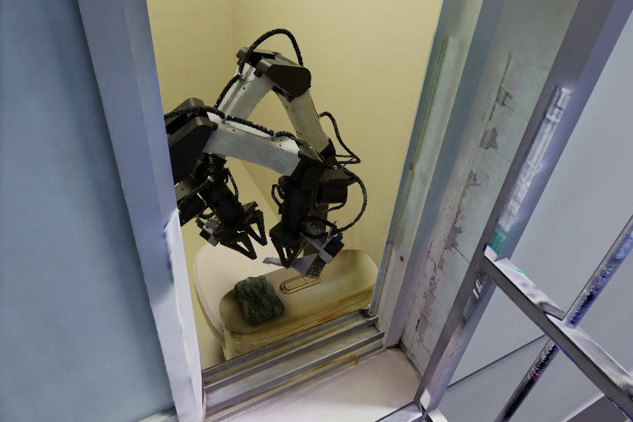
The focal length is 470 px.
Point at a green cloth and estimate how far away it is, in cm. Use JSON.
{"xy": [252, 289], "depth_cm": 112.0}
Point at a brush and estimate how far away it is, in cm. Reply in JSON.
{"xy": [300, 264], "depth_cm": 102.5}
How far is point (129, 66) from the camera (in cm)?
36.3
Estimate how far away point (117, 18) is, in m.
0.34
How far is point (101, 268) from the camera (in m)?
0.49
